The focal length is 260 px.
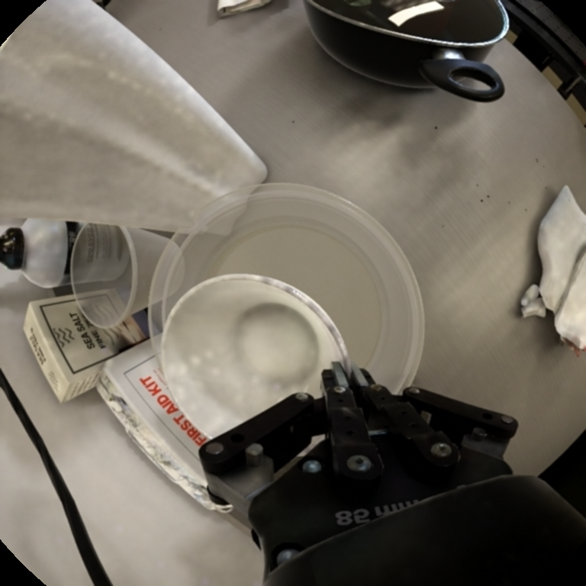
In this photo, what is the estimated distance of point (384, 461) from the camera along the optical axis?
0.07 meters

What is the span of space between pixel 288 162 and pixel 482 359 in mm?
334

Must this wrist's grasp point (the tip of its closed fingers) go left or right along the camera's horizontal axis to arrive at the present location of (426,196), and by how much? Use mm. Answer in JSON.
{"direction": "right", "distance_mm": 117}

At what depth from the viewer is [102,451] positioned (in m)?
0.20

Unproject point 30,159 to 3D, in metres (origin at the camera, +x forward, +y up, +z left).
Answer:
(0.061, 0.056, 0.111)

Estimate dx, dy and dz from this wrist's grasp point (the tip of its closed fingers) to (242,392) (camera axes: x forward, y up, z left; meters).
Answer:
(0.051, -0.033, 0.074)

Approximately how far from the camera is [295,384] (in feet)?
0.72

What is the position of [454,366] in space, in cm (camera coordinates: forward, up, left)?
(26.9, -8.9, -19.5)

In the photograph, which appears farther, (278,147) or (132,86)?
(278,147)

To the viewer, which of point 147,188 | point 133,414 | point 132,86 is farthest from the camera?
point 133,414

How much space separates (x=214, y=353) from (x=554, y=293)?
381 mm

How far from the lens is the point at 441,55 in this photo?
143 mm

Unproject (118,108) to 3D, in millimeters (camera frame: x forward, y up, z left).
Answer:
(86, 90, 85)

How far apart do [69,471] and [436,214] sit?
477 millimetres

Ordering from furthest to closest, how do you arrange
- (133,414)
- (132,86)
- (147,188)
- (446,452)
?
(133,414)
(147,188)
(132,86)
(446,452)

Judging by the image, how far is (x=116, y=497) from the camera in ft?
0.56

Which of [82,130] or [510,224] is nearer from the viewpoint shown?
[82,130]

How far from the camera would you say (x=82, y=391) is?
20.8 centimetres

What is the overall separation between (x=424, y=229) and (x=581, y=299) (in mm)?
252

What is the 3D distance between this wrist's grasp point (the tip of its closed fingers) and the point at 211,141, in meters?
0.19

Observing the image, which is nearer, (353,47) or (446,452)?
(446,452)

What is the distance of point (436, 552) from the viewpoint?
0.062ft

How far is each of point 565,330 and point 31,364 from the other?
63.7cm

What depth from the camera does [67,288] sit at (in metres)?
0.28

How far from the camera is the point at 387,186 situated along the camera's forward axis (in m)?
0.26

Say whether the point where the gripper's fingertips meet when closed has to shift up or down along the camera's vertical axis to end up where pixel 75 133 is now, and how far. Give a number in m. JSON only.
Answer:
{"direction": "up", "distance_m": 0.122}

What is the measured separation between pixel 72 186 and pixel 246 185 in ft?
0.64
